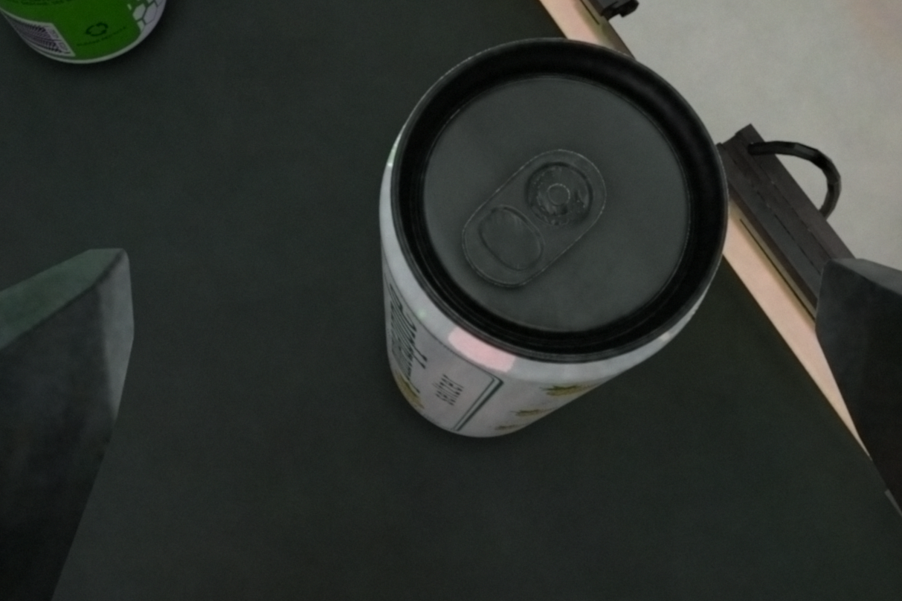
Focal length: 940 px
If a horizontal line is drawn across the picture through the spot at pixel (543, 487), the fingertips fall above it.
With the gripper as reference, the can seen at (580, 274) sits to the right.
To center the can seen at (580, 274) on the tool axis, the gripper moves 1.8 cm right and 1.5 cm down.
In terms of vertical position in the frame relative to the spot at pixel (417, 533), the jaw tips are further up.
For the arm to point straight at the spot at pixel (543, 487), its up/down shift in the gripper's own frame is 14.0 cm down.
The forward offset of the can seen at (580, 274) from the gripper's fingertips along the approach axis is 3.1 cm.
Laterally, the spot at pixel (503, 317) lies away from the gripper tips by 0.6 cm right.
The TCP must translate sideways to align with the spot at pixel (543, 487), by 3.1 cm right.
